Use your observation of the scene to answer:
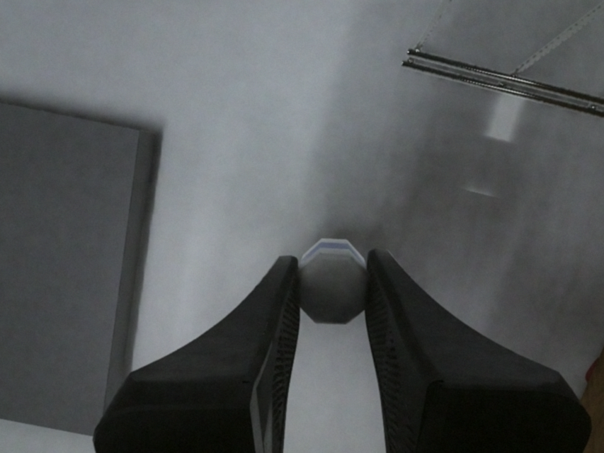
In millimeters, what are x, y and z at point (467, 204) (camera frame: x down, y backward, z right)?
(-9, -158, 69)

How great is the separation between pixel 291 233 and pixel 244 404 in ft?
0.370

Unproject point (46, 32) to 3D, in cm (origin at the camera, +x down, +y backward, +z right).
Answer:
(-7.8, -16.1, -10.2)

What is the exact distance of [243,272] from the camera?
169mm

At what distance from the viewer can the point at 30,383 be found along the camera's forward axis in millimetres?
167

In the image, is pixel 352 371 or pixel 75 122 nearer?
pixel 75 122

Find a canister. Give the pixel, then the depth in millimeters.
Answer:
(324,287), 113 millimeters

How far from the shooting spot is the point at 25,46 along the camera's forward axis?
0.532 feet

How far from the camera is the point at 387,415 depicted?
91mm

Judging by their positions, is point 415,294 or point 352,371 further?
point 352,371

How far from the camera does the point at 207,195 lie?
0.542 ft

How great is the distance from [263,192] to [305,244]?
0.028 metres

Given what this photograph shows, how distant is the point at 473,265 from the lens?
0.530 ft

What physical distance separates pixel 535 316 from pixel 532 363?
0.121m

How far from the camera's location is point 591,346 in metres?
0.163

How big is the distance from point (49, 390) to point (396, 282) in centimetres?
15.7

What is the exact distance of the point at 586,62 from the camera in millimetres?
148
